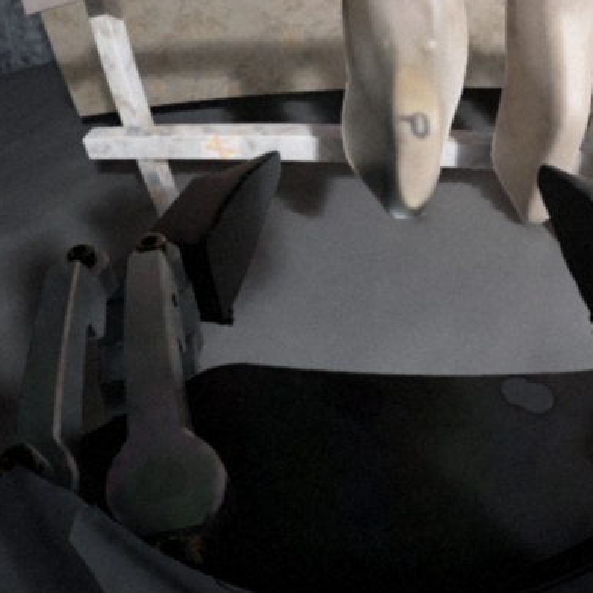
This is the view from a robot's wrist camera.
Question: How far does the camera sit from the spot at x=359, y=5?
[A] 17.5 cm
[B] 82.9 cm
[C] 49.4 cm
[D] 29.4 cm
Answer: [A] 17.5 cm

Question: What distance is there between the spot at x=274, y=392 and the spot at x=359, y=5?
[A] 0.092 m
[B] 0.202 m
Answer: [B] 0.202 m

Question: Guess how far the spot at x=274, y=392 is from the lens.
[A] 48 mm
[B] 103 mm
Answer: [A] 48 mm

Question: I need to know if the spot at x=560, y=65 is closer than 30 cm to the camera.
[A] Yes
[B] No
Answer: [A] Yes

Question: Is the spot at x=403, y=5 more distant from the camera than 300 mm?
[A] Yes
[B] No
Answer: [B] No

